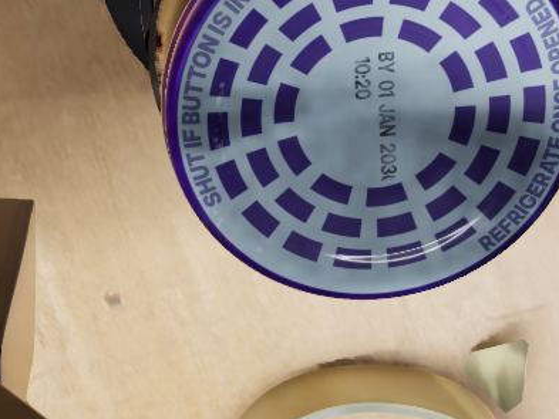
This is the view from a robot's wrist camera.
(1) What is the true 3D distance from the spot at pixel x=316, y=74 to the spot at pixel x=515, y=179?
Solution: 4 cm.
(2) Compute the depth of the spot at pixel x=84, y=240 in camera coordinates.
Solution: 36 cm.
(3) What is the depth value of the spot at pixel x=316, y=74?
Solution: 20 cm.
